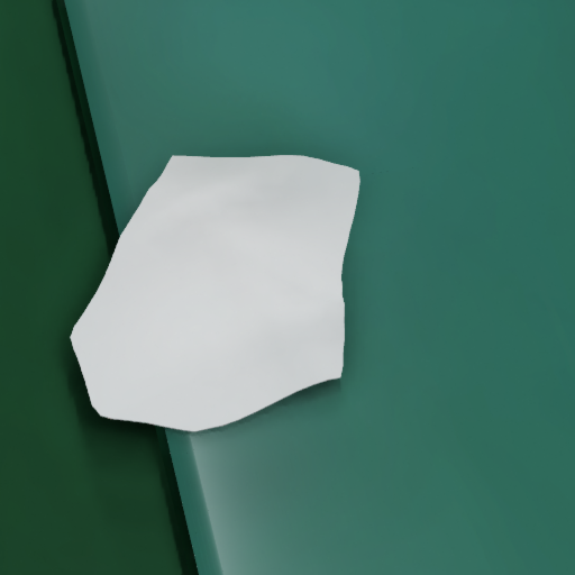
Less than 700 millimeters from the camera: is that where the spot at pixel column 122, row 413 is? True or false?
True
What depth would a depth sensor at the camera report for the spot at pixel column 99, row 319? (in mm)
550 millimeters
How far from the spot at pixel column 225, row 272 is the spot at pixel column 99, row 319? (in mm)
35 millimeters
camera to the spot at pixel column 225, row 272 distance pls
(in mm)
559 millimeters
how far is the spot at pixel column 554, row 271 from the spot at pixel column 33, row 139 in real life
(in mm)
149 millimeters
What's the camera's distance to the spot at pixel column 33, row 139? (in mm)
597 millimeters
Are the camera and the spot at pixel column 18, row 304 separated by more than 360 millimeters? True or false?
True
the depth at the spot at pixel column 554, row 271? (in mm)
575 millimeters
